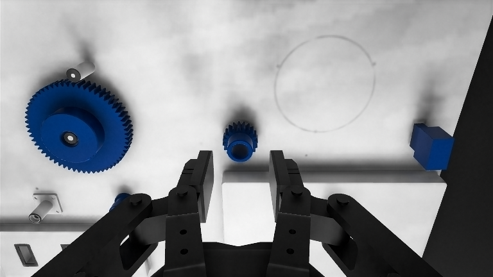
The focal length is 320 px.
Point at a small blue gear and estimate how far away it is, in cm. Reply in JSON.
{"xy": [237, 134], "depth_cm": 19.3}
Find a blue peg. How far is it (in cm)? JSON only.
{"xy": [437, 150], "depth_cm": 18.2}
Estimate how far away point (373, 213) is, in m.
0.220
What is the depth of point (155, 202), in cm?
13.9
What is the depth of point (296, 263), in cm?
9.6
